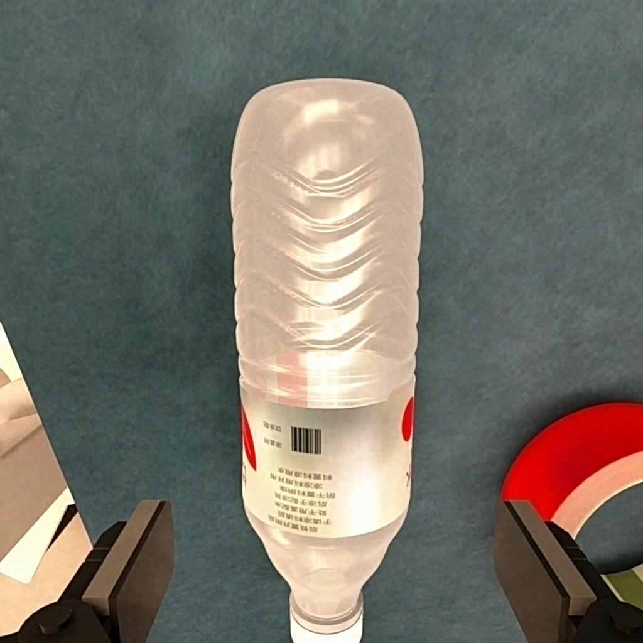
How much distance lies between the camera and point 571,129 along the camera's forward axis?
8.66 inches

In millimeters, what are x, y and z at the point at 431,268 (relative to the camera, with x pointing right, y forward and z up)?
(49, 233, 23)

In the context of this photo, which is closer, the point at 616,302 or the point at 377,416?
the point at 377,416

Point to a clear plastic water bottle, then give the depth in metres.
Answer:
[294,285], 0.168 metres

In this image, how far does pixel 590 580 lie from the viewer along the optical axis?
111 mm

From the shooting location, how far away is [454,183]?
22.5 centimetres

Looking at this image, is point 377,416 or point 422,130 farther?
point 422,130

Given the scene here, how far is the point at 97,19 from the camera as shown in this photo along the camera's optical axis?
211 mm

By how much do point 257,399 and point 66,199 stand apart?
0.125 m

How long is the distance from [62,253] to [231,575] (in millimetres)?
176

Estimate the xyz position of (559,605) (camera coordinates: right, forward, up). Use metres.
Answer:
(0.046, 0.102, -0.055)

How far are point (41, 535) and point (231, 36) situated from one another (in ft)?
2.914

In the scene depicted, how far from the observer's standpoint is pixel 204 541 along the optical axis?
0.263m

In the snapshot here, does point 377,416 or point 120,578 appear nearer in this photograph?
point 120,578

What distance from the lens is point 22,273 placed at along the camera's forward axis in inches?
9.19

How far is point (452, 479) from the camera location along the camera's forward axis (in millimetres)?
255

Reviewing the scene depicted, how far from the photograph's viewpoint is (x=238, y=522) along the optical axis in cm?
26.0

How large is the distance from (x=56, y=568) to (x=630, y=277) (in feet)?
4.004
